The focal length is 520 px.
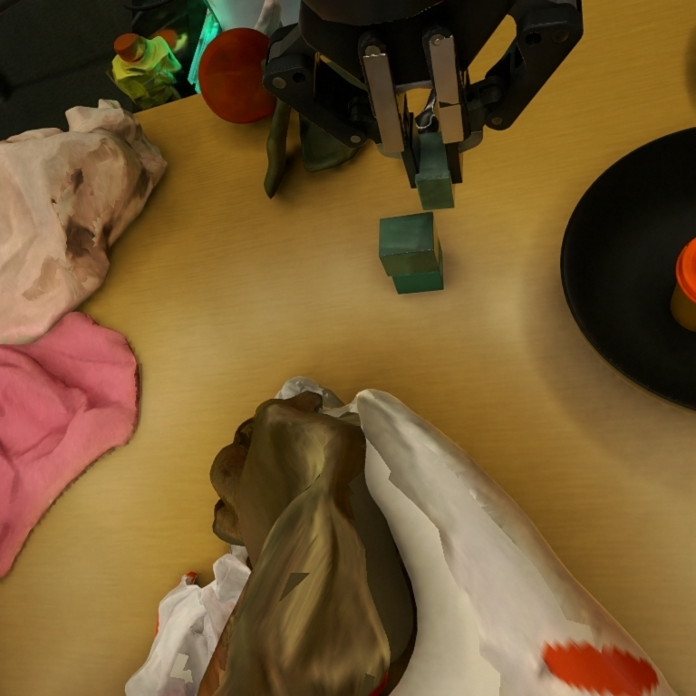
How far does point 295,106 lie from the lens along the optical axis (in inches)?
9.55

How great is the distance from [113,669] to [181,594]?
0.088 metres

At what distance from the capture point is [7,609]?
0.408m

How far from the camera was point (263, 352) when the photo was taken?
416mm

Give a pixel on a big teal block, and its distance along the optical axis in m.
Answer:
[417,244], 0.346 m

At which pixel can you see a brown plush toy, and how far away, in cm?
(311,630), 21.3 cm

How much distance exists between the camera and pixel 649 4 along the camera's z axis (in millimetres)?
417

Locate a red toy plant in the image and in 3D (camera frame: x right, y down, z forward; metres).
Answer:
(232,65), at (-0.099, -0.242, 0.448)

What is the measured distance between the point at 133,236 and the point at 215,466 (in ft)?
0.937

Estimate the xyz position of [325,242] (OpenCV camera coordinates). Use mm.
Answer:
(-18, -88, 434)

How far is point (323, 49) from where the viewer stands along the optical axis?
214 mm

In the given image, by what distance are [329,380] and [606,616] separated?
0.234 m

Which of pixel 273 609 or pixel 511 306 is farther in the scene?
pixel 511 306

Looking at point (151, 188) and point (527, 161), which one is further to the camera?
point (151, 188)

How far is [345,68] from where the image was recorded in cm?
22.3

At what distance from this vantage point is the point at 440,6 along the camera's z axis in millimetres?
193

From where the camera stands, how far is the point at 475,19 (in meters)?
0.197

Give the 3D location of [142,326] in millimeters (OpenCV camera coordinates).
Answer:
(-182, -19, 463)

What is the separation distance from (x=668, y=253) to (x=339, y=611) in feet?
0.975
